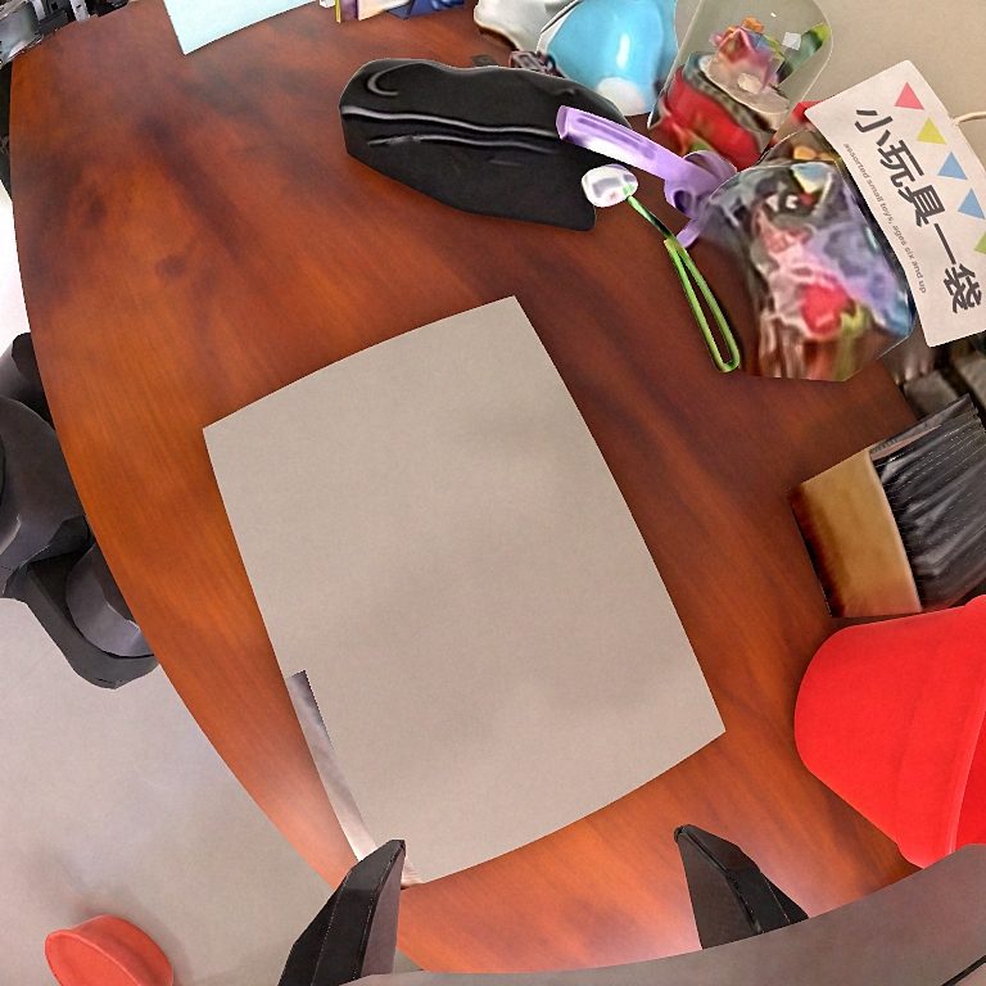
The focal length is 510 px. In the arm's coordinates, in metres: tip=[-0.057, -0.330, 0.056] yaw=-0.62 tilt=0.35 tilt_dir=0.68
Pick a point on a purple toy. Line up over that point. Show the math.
Purple toy: pixel (699, 172)
Going straight down, the gripper lands at: (502, 751)
Offset right in the picture ≈ 0.121 m
Offset up in the picture ≈ 0.307 m
Picture right, in the arm's axes = (cos(yaw), sin(yaw)) = (cos(-0.62), sin(-0.62)) = (0.814, -0.581)
Picture up, in the arm's axes = (-sin(yaw), cos(yaw)) = (0.581, 0.814)
Move = offset right × picture right + offset up × picture up = 0.121 × (0.814, -0.581) + 0.307 × (0.581, 0.814) = (0.277, 0.180) m
Goal = tip + move = (-0.057, -0.330) + (0.277, 0.180) = (0.220, -0.150) m
Length of the move = √(0.277² + 0.180²) = 0.330 m
Lined up already (within 0.02 m)? 0.330 ≥ 0.02, so no
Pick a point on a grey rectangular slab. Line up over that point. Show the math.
Grey rectangular slab: pixel (434, 583)
Going straight down, the gripper lands at: (502, 751)
Offset right in the picture ≈ -0.028 m
Offset up in the picture ≈ 0.071 m
Picture right, in the arm's axes = (cos(yaw), sin(yaw)) = (cos(-0.62), sin(-0.62)) = (0.814, -0.581)
Picture up, in the arm's axes = (-sin(yaw), cos(yaw)) = (0.581, 0.814)
Move = offset right × picture right + offset up × picture up = -0.028 × (0.814, -0.581) + 0.071 × (0.581, 0.814) = (0.018, 0.074) m
Goal = tip + move = (-0.057, -0.330) + (0.018, 0.074) = (-0.039, -0.256) m
Length of the move = √(0.018² + 0.074²) = 0.076 m
Lined up already (within 0.02 m)? 0.076 ≥ 0.02, so no
